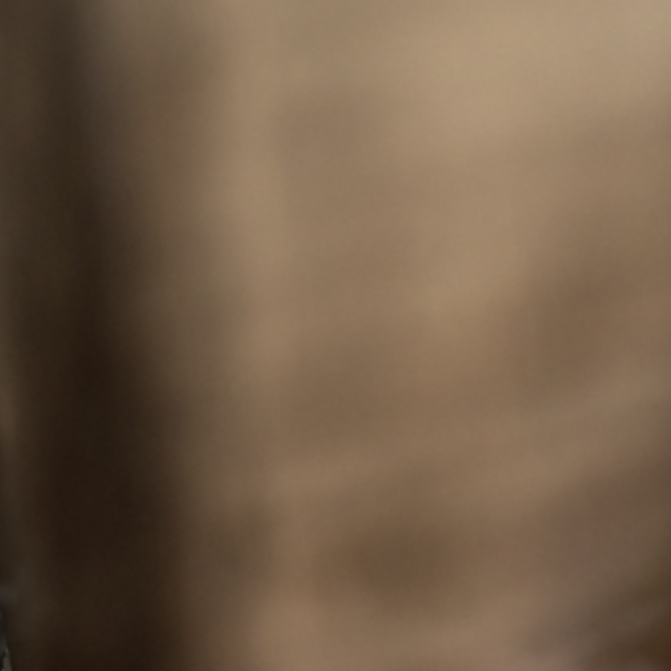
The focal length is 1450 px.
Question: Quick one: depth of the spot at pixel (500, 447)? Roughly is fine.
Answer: 3 inches.

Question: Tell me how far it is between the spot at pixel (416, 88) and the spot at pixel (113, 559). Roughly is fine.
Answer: 1 inch.

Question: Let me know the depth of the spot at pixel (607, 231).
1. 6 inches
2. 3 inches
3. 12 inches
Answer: 2

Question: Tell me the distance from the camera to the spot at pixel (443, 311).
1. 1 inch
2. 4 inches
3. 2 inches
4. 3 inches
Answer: 4

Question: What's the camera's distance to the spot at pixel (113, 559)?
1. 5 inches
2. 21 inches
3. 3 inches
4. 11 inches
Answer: 3

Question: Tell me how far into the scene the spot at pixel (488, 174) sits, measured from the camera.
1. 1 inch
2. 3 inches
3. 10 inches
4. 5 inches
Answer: 2

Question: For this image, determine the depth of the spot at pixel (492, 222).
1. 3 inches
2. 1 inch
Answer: 1

